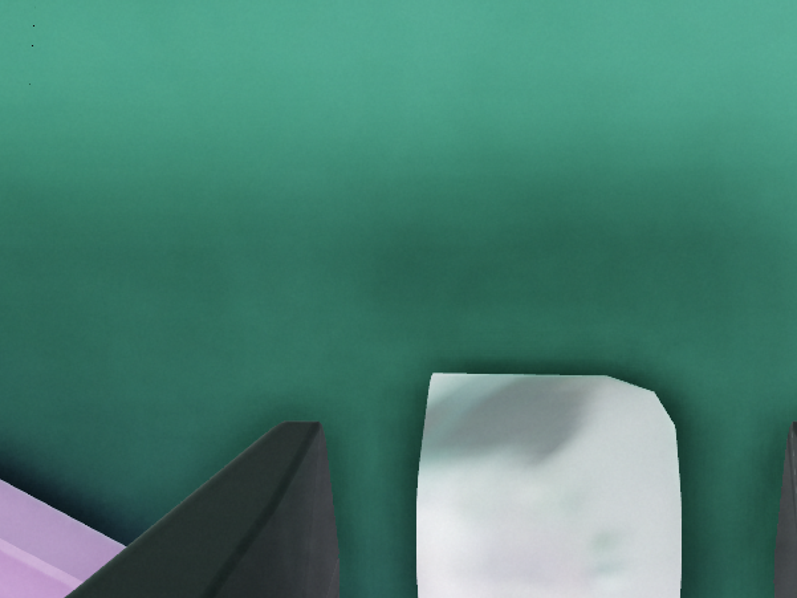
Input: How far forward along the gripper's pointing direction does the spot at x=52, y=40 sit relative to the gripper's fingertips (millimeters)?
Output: 8 mm
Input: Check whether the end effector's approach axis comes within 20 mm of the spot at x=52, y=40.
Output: no
